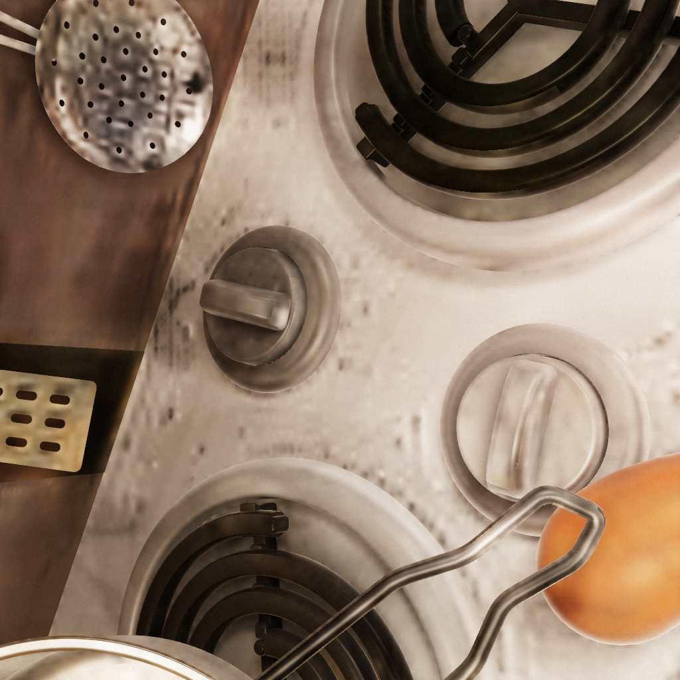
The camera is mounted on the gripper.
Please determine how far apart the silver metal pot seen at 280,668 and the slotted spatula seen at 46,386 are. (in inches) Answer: 5.2
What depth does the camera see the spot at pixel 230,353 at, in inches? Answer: 9.6
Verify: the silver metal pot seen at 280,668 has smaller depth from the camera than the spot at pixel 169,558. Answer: yes
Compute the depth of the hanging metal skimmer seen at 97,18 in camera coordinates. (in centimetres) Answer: 21.3
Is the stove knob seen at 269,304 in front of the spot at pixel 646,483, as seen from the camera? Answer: no
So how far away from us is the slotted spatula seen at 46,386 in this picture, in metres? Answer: 0.230
